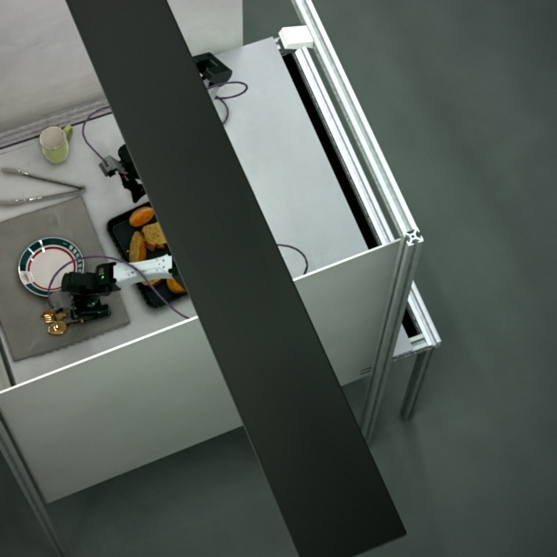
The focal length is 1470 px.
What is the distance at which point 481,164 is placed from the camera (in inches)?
220.58

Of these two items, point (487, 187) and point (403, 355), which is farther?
point (487, 187)

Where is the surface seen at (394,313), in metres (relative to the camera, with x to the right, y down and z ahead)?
(0.311, 0.094, 3.936)

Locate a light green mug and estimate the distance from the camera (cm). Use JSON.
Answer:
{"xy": [55, 140], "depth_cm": 470.6}

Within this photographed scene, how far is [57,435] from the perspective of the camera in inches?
151.98

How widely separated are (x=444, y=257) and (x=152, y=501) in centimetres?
140.3

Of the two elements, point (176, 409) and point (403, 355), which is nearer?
point (176, 409)

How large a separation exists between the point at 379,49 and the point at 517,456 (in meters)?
1.718

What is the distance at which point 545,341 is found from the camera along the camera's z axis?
5322 millimetres

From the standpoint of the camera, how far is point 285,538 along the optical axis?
5.018 meters

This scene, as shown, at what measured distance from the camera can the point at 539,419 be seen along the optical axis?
17.077 feet

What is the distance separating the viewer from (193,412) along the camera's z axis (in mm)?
4148

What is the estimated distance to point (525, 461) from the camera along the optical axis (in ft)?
16.875

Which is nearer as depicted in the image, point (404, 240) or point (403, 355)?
point (404, 240)

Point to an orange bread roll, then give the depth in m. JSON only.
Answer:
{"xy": [136, 219], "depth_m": 4.590}

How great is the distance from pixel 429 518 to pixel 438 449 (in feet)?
0.817

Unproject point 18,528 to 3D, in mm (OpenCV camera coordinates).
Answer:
(-887, 855, 5012)

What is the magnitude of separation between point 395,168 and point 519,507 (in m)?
1.371

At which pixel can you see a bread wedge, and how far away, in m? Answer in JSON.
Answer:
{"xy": [135, 244], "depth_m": 4.567}

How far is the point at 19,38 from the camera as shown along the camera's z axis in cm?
437.7
